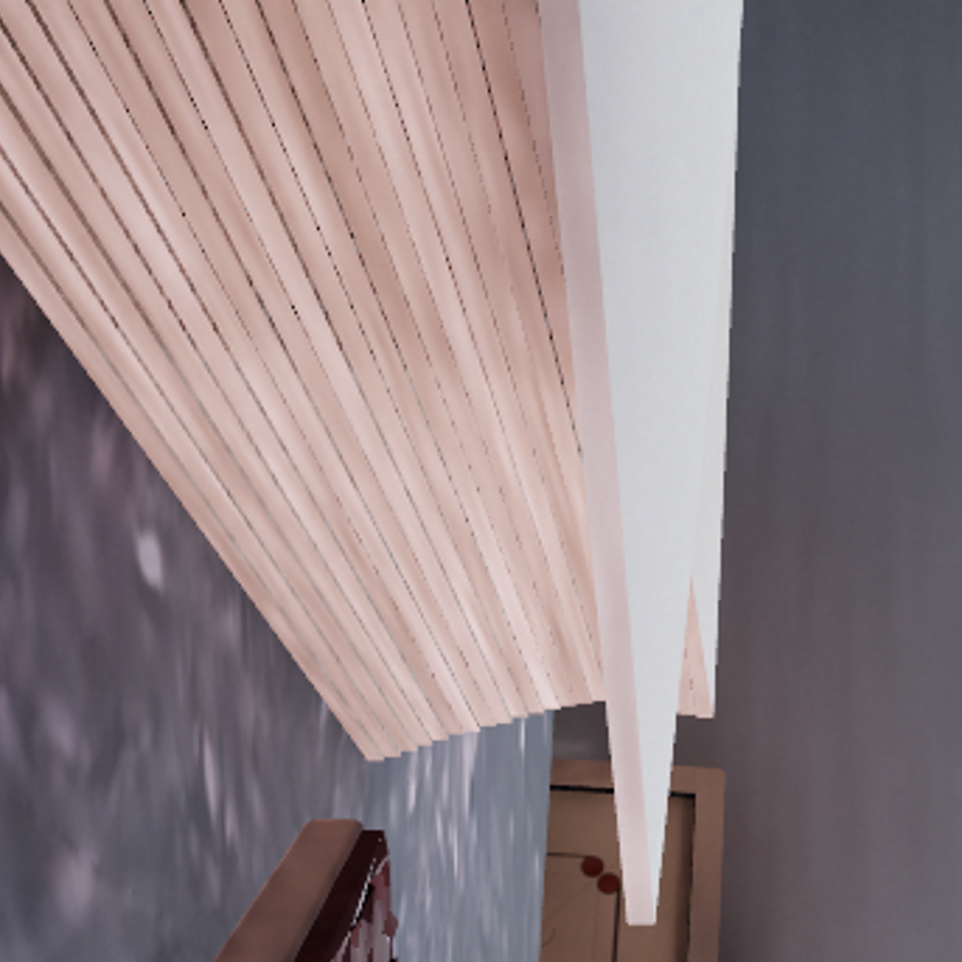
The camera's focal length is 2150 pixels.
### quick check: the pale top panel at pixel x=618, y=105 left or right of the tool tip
left

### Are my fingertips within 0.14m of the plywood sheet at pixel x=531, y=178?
Yep

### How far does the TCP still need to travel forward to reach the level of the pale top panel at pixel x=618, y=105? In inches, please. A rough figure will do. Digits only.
1

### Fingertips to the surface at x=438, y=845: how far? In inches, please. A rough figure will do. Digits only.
15

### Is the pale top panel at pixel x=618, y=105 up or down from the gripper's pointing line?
up

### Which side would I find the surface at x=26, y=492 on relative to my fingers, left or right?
left

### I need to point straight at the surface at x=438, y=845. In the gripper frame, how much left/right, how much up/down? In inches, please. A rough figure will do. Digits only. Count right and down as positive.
-4, 5

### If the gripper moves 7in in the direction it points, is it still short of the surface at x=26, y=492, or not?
Nope

